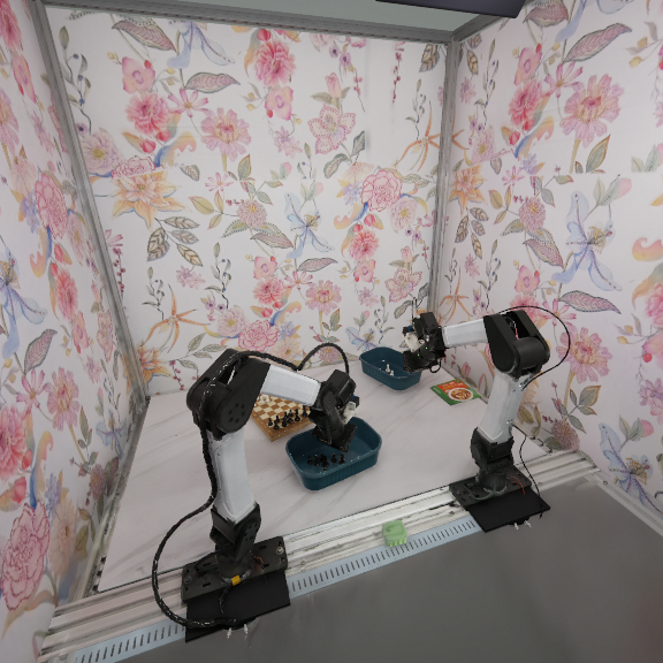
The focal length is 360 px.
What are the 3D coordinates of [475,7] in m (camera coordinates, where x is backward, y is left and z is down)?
(-0.346, -0.143, -0.322)

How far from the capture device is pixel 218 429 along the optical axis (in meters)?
0.57

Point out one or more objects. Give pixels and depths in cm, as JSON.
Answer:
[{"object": "green block", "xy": [391, 530], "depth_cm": 77.2}]

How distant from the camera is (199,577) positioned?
2.327 feet

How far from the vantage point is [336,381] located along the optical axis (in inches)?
33.40

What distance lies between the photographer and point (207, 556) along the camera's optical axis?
0.69 metres

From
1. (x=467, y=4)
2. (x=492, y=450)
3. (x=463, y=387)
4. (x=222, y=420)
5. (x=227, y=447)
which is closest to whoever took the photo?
(x=467, y=4)

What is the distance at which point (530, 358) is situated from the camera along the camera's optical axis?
0.70 metres

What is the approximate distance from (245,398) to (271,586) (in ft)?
1.30

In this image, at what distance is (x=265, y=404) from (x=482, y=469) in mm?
699

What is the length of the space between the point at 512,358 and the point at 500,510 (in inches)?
15.16

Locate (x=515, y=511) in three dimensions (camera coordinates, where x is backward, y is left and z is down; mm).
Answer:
(-821, -420, 410)

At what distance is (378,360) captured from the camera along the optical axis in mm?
1500

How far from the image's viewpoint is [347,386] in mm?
862

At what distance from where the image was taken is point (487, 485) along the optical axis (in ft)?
2.81

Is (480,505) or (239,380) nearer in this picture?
(239,380)

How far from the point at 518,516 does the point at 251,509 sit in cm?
59.2

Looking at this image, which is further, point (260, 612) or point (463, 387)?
point (463, 387)
